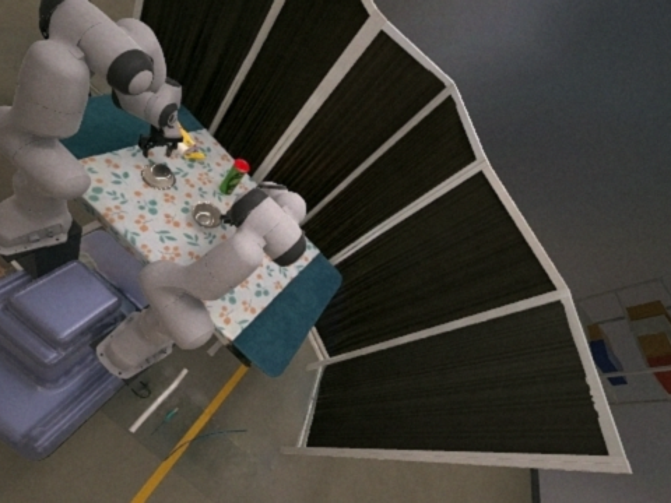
| the steel bowl at column 162, row 180 depth (meters) | 1.25 |
| sensor-to-point at column 252, row 348 distance (meters) | 1.22 |
| estimated 3D distance, the point at column 252, row 348 to the point at column 127, row 220 (meters) | 0.69 |
| larger camera distance the point at column 228, row 115 or the point at column 406, row 189 | point at column 228, row 115 |
